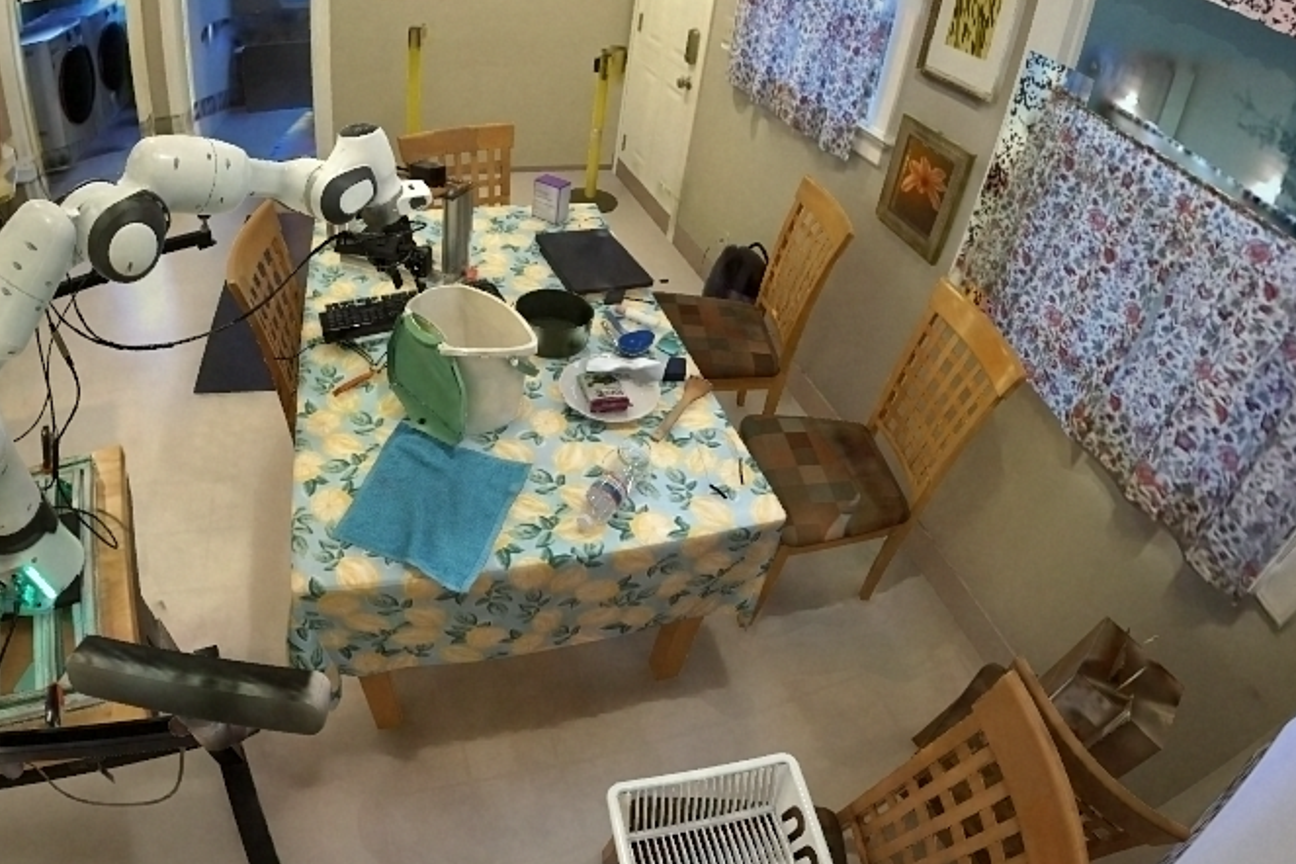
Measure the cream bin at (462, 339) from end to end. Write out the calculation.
Physical size ≈ 30.8 cm
Opposite edges: (424, 431), (493, 295)
Size in pixels = sqrt((493 - 424)^2 + (431 - 295)^2) = 153 px
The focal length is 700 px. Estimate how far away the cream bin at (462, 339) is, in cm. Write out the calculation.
Distance = focal length * physical size / size in pixels = 700 * 30.8 / 153 = 140.9 cm
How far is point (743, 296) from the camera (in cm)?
265.3
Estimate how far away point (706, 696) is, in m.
1.72
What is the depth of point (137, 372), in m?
2.45
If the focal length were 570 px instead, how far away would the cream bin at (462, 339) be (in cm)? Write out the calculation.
Distance = focal length * physical size / size in pixels = 570 * 30.8 / 153 = 114.7 cm
